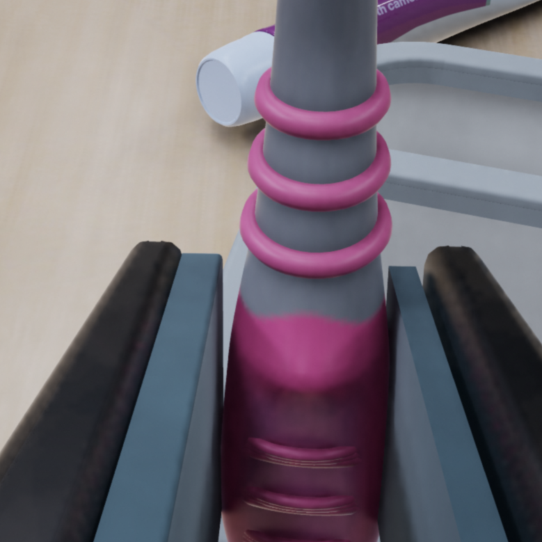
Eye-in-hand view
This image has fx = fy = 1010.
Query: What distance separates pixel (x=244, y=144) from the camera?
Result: roughly 358 mm
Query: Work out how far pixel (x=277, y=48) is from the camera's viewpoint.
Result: roughly 63 mm
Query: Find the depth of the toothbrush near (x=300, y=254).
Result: roughly 65 mm
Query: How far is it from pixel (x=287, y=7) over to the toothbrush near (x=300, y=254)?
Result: roughly 15 mm
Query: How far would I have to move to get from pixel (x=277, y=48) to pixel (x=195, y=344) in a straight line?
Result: roughly 19 mm
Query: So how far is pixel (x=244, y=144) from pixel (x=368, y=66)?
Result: roughly 297 mm
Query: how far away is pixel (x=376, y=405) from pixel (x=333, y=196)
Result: roughly 17 mm
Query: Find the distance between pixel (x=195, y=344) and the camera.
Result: roughly 60 mm
